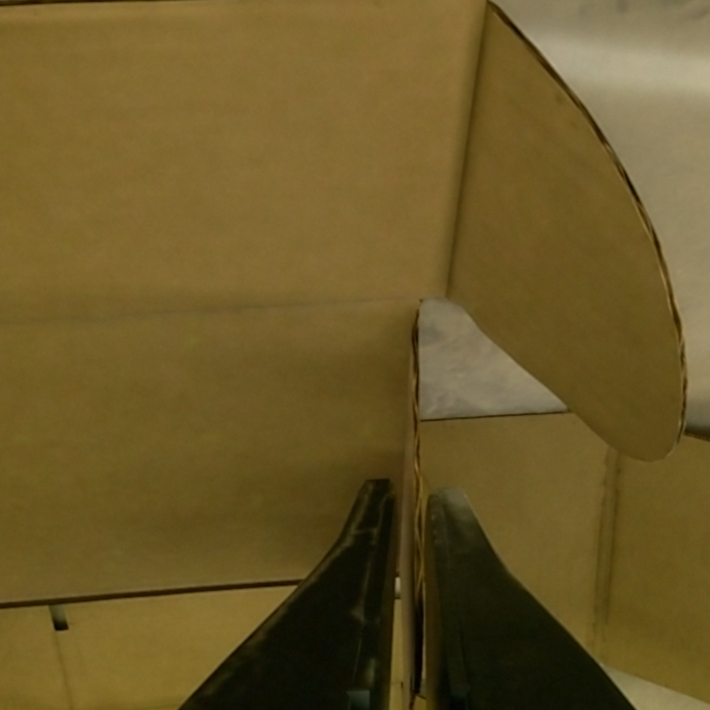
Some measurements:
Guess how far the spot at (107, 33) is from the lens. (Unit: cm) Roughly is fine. 10
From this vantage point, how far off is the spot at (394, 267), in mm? 139
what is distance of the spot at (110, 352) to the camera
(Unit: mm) 153
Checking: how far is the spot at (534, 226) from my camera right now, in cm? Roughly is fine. 11
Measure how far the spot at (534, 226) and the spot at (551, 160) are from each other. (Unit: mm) 12
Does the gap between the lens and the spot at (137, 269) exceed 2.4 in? Yes.
